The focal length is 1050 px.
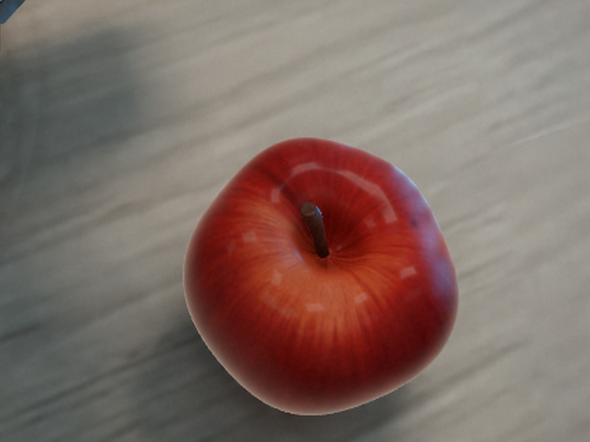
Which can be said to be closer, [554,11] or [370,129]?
[370,129]

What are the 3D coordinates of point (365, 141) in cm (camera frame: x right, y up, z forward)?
(2.5, 2.8, 36.6)

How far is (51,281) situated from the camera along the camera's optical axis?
331 mm

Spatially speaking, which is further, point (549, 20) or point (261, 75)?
point (549, 20)

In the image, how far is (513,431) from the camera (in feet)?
1.071

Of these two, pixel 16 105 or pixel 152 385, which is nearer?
pixel 152 385

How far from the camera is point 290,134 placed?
364mm

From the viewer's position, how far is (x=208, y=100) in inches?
14.40

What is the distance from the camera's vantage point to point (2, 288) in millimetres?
328

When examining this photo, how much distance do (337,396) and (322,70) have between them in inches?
5.69

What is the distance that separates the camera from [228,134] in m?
0.361

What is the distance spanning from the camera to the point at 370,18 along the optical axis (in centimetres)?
38.9

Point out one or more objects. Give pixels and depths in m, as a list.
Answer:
- red apple [309, 291]: 0.260 m

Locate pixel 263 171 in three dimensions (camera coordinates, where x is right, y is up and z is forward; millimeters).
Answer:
(-8, 13, 275)

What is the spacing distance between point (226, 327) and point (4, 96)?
140 millimetres

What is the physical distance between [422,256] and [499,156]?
0.115 metres

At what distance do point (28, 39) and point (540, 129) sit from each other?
0.602ft

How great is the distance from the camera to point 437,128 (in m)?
0.371
